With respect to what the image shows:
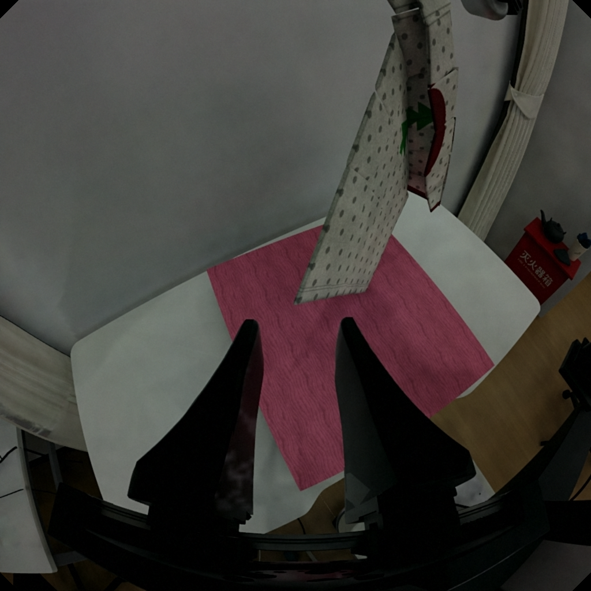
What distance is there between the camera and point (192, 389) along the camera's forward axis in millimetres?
527

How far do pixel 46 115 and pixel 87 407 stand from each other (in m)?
0.613

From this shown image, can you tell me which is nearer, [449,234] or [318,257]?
[318,257]

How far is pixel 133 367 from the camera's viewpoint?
0.555m

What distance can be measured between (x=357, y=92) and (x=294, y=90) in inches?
6.65

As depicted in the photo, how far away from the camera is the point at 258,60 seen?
1.218ft

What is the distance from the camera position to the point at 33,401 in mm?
419

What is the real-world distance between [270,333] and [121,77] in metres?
0.520

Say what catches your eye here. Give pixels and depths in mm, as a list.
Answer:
- teapot [555,235]: 887 mm

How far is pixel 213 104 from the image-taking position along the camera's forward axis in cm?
40.4

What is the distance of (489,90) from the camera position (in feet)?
2.214

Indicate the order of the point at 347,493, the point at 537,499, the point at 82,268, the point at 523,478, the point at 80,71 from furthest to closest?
the point at 82,268 > the point at 523,478 > the point at 80,71 > the point at 347,493 > the point at 537,499

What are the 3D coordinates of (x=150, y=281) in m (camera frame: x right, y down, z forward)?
(-0.363, -0.034, 0.637)

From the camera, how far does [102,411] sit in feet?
1.625

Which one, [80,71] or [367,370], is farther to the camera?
[80,71]

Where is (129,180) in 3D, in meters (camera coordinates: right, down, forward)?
(-0.309, -0.213, 0.426)

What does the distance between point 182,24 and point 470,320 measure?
32.58 inches

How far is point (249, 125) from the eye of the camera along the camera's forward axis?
474 mm
